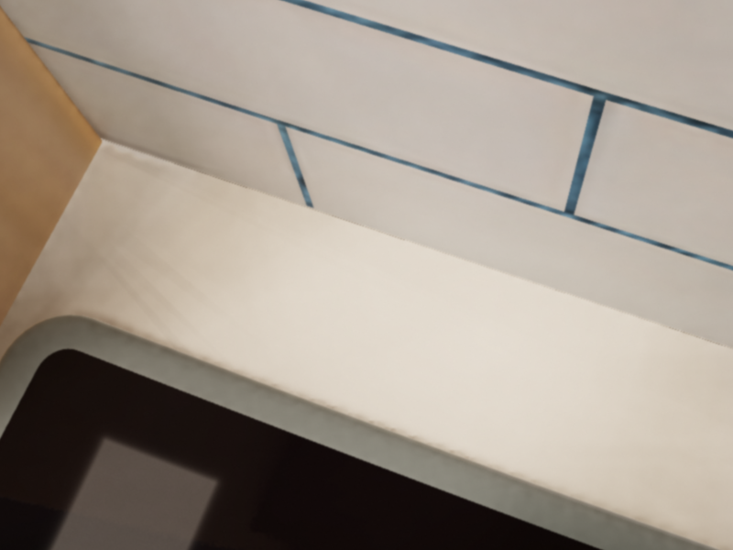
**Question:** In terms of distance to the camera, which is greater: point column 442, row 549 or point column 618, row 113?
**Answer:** point column 442, row 549

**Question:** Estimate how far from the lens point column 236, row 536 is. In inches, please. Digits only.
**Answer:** 6.5

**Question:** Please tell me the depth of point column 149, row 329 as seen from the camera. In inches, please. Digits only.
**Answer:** 7.2

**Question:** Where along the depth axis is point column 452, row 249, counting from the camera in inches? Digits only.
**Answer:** 7.1

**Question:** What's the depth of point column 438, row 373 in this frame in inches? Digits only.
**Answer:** 6.9

